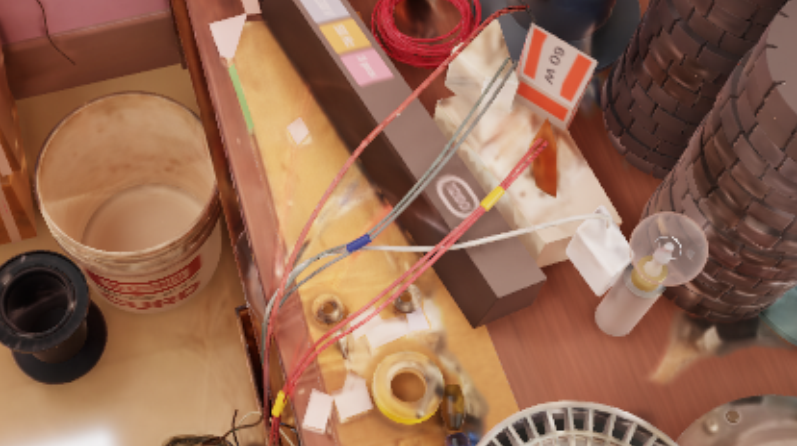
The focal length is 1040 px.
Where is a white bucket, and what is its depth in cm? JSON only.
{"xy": [151, 189], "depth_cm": 181.5}
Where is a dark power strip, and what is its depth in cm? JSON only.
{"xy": [308, 22], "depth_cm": 93.5}
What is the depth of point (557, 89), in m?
0.85
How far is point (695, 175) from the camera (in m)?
0.74
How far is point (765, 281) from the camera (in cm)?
76.9
